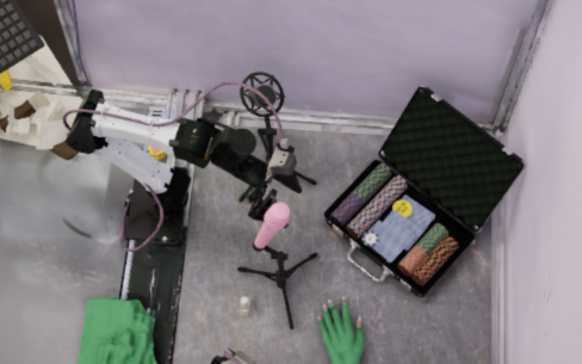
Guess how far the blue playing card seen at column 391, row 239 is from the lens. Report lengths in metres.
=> 2.64
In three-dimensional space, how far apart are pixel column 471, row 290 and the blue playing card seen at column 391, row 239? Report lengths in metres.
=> 0.22
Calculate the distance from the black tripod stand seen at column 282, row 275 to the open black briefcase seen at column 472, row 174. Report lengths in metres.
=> 0.49
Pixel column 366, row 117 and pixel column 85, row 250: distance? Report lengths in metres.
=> 0.76
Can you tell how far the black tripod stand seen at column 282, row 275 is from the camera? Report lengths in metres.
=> 2.54
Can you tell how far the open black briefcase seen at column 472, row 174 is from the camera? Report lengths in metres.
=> 2.60
